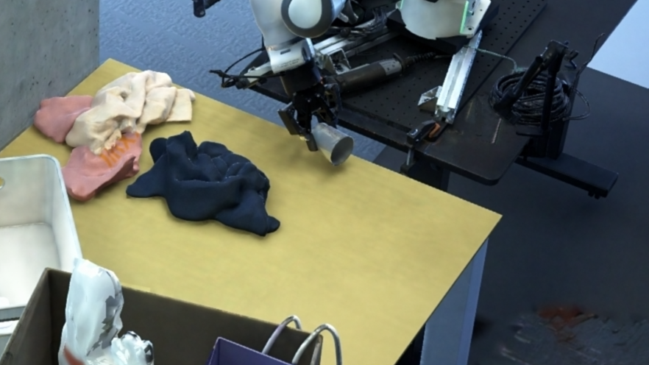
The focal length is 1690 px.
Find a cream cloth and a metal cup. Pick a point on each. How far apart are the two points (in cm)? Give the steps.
Cream cloth: at (129, 95), depth ≈ 341.2 cm
Metal cup: at (332, 137), depth ≈ 327.5 cm
Gap across the image ≈ 41.4 cm
Depth gap = 341.2 - 327.5 = 13.7 cm
Straight-line distance = sqrt(gap across the image^2 + depth gap^2) = sqrt(41.4^2 + 13.7^2) = 43.6 cm
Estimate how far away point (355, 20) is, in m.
3.573
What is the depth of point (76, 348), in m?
2.507
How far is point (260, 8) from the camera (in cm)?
323.1
